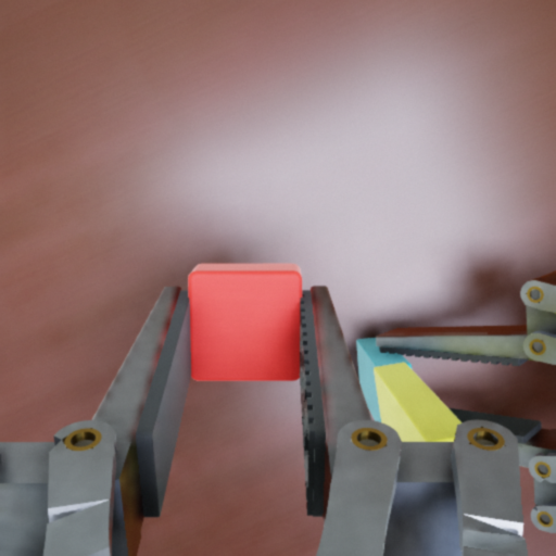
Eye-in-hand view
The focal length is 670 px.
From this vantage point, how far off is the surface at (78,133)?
12.6 inches.
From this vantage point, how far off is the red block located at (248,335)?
6.9 inches.
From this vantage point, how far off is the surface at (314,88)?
12.5 inches.
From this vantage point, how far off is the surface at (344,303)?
12.9 inches.
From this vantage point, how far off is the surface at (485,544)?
3.6 inches.
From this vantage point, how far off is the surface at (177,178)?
12.7 inches.
